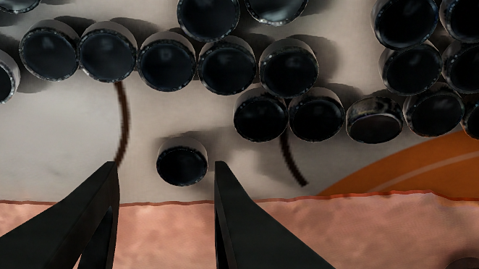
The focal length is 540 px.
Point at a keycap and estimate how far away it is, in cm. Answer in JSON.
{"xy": [56, 37], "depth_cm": 14.7}
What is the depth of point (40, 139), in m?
0.18
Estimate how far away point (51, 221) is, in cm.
12.1
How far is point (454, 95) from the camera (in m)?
0.16
